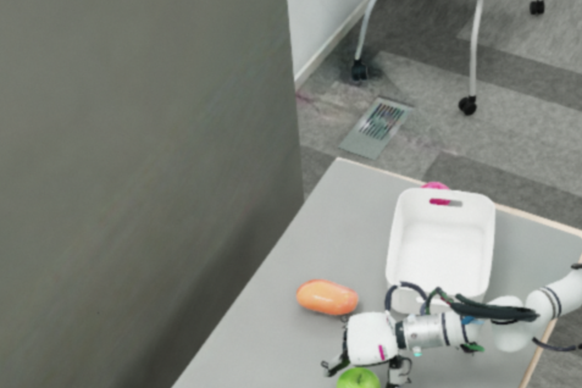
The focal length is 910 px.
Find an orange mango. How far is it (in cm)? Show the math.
Pixel: (343, 303)
Edge pixels: (298, 287), (356, 307)
Span in the image = sqrt((356 - 298)**2 + (307 - 287)**2) = 61 px
Real span ~ 12.3 cm
Depth = focal length * real span / span in the image = 910 * 12.3 / 61 = 183.5 cm
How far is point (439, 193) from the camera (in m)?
1.942
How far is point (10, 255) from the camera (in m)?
1.501
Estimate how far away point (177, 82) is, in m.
1.769
